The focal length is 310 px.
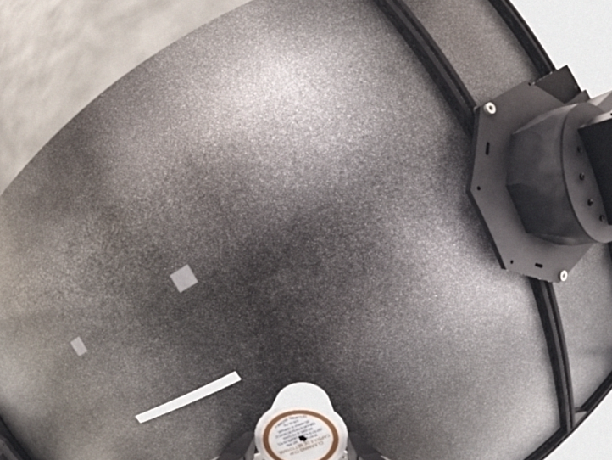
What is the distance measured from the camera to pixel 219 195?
27.8 centimetres

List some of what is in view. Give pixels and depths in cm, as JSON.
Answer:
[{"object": "white coffee capsule", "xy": [313, 444], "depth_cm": 14.4}]

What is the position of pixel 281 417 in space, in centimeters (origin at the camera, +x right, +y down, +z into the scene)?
(-1.3, 10.0, 14.5)

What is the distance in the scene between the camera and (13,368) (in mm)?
270

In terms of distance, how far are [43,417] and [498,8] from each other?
84.1 cm

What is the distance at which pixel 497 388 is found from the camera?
11.80 inches

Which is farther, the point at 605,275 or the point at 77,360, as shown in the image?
the point at 605,275

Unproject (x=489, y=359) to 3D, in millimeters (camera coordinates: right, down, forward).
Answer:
(214, 151, 297)

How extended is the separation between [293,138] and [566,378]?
475 millimetres

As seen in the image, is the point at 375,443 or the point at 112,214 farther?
the point at 375,443

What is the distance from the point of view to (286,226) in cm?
28.2

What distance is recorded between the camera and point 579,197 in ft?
0.58

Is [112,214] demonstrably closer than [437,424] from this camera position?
Yes

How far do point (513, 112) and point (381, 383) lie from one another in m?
0.31

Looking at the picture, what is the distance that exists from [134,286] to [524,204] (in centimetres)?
38.1

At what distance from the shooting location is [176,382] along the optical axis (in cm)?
28.2

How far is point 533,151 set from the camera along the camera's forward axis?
211 millimetres

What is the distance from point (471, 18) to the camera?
0.28 m
